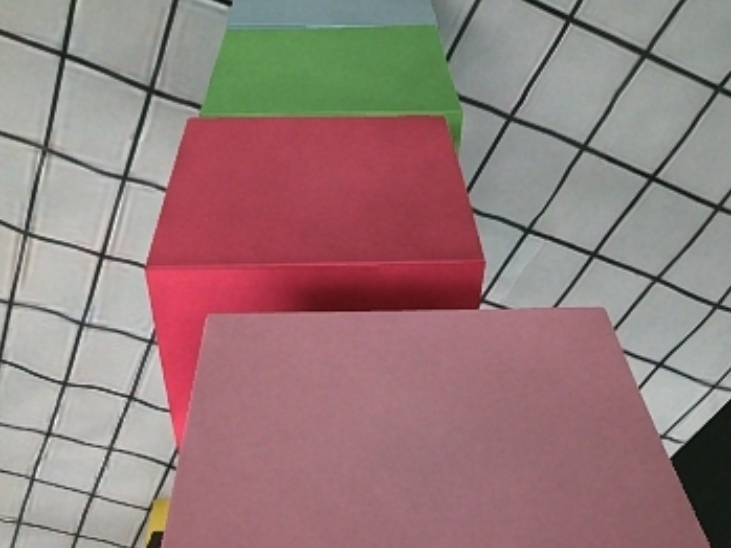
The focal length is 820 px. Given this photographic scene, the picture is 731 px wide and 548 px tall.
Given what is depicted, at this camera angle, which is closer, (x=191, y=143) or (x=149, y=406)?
(x=191, y=143)

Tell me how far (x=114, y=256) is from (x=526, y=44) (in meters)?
0.221

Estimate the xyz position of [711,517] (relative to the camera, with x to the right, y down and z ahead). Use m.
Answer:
(0.252, 0.178, 0.602)

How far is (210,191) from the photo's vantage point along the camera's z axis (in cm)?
19.2

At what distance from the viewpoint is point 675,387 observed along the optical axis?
0.476 m

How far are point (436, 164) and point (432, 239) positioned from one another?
0.110 ft

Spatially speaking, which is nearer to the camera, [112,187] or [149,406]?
[112,187]

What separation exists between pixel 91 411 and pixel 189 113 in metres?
0.205

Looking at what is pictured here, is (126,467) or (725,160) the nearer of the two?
(725,160)

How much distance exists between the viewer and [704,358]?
0.464m

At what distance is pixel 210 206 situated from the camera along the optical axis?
187 millimetres

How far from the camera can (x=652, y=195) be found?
15.87 inches

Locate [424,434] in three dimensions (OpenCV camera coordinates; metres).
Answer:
(0.008, 0.023, 0.118)

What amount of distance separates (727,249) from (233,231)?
321 mm

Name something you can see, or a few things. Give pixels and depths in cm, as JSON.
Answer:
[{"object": "green cube", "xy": [399, 86], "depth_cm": 24.0}]

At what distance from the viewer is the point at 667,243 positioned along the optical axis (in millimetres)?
418

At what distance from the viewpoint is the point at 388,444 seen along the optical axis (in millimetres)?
116

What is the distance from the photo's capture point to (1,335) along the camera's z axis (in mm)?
440
